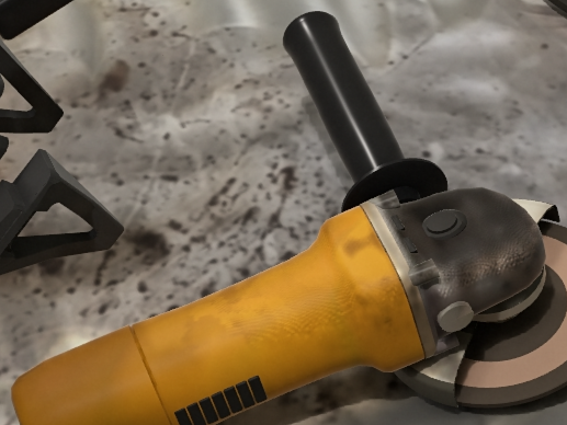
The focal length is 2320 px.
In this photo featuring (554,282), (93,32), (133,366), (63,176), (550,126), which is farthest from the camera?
(93,32)

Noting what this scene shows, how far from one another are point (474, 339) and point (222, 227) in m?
0.171

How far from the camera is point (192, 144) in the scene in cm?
133.9

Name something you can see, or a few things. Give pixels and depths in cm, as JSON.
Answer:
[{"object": "yellow angle grinder", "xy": [449, 275], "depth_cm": 113.9}]

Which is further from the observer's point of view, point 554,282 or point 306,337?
point 554,282

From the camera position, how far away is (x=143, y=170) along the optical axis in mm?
1327

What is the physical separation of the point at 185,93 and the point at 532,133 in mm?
207

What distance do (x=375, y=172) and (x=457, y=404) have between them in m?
0.126

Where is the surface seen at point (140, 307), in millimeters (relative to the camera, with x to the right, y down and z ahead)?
(-77, 51, 1252)

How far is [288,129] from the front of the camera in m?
1.341

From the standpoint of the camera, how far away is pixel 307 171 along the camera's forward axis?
131.6cm

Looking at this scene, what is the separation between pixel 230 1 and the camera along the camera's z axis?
4.677ft

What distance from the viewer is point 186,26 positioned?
1.412 meters

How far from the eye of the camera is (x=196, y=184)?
131.5 centimetres

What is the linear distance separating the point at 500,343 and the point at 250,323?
140 millimetres

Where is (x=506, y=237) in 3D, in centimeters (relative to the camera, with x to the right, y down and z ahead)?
(11.0, 1.2, 115.0)

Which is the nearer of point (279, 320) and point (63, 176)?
point (63, 176)

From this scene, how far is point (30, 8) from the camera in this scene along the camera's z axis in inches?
41.07
